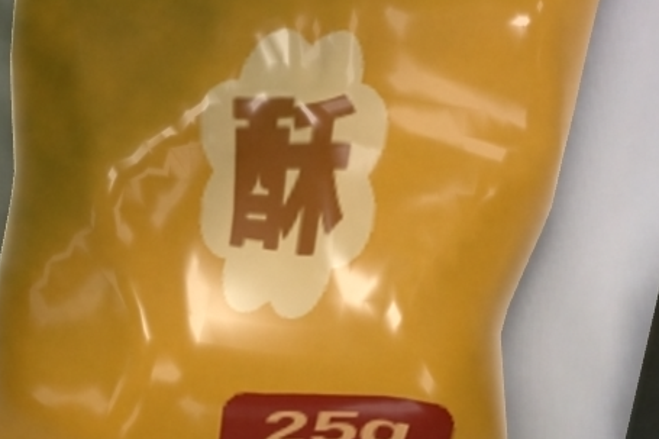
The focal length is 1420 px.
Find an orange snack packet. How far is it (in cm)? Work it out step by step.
Position in the image: (304, 438)
Opposite edges: (13, 185), (538, 239)
Span in the image = √((538 - 13)² + (239 - 185)²) = 528 px
Physical span ≈ 5.1 cm
Distance from the camera = focal length × physical span / span in the image = 1420 × 5.1 / 528 = 13.7 cm
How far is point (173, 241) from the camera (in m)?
0.14
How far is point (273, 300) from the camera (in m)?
0.13
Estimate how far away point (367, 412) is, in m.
0.13
